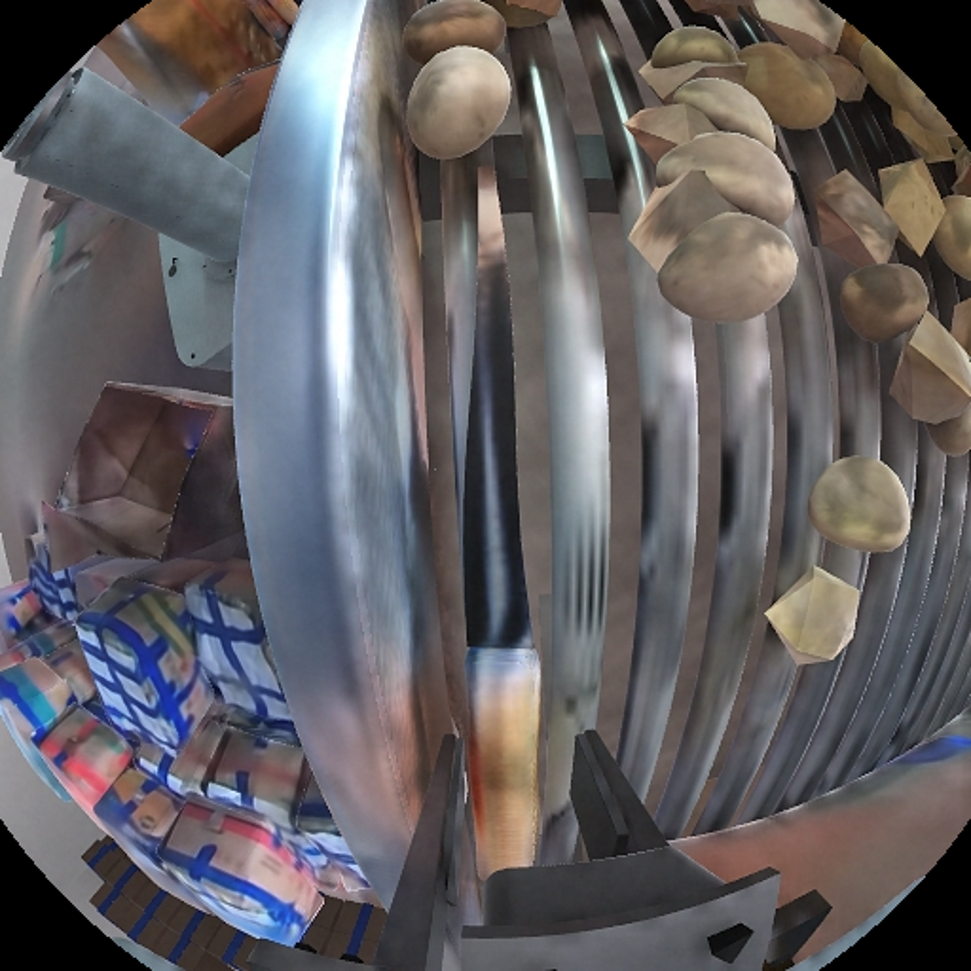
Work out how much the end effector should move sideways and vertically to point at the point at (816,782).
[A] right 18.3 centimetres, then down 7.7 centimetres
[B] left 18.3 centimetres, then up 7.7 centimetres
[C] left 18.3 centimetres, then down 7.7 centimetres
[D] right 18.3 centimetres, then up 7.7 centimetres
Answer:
A
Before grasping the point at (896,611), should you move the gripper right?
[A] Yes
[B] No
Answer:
A
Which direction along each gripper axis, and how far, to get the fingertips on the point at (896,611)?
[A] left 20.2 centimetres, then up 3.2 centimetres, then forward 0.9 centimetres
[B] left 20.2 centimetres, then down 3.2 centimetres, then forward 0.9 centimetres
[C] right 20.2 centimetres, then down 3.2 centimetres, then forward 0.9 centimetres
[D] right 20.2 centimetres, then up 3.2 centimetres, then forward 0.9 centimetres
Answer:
D
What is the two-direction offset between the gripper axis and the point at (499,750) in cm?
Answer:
left 0.7 centimetres, then up 0.3 centimetres
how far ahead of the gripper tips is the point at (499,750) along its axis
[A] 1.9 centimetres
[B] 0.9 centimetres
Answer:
B
